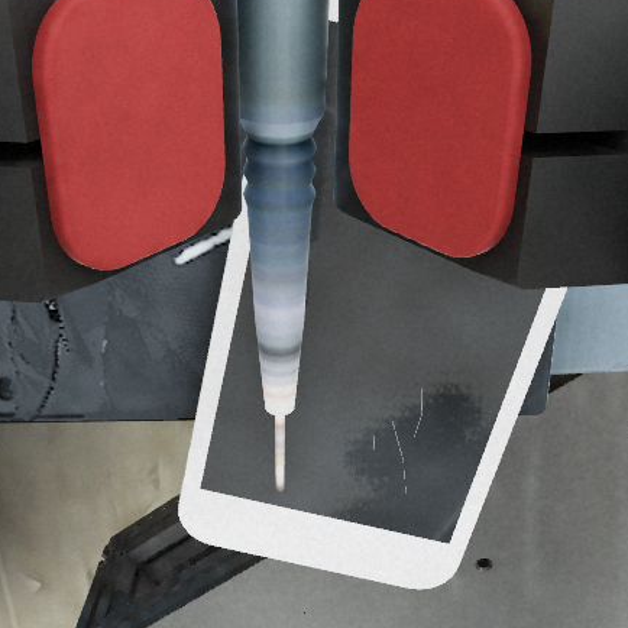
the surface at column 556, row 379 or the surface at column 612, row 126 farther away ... The surface at column 556, row 379.
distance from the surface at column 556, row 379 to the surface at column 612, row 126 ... 0.536 m.
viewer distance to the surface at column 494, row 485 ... 0.655 m.
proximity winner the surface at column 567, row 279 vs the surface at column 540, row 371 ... The surface at column 567, row 279.
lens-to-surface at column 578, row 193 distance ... 0.118 m.
